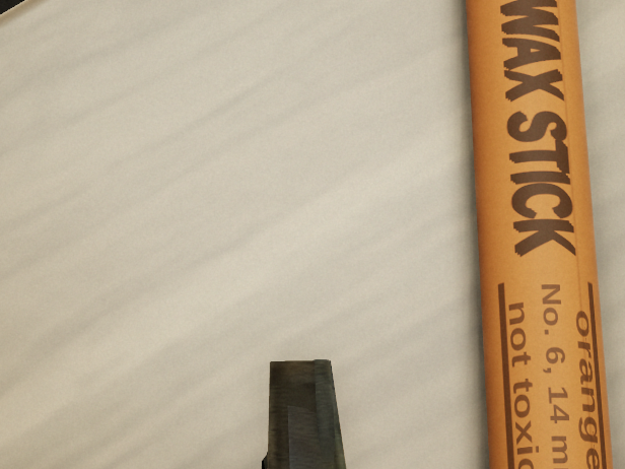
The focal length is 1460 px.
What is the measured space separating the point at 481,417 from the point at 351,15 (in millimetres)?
61

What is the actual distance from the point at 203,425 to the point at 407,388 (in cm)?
2.7

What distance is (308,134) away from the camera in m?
0.203

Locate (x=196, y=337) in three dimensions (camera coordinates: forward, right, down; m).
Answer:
(0.192, -0.015, 0.014)

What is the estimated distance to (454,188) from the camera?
20.1 centimetres

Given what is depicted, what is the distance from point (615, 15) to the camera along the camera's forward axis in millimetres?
211

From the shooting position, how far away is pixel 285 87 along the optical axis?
206 millimetres

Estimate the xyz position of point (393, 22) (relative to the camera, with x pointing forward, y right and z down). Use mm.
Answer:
(210, 11, -30)

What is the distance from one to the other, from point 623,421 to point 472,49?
2.07 inches

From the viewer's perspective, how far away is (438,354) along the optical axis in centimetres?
19.2

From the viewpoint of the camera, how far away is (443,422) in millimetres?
189

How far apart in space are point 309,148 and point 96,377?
0.142 feet

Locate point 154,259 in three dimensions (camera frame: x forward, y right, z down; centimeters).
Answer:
(19.6, -2.1, 0.3)

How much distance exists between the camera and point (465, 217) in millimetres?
199

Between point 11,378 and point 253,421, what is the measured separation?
0.032m

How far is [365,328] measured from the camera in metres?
0.193

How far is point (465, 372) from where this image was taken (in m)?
0.192
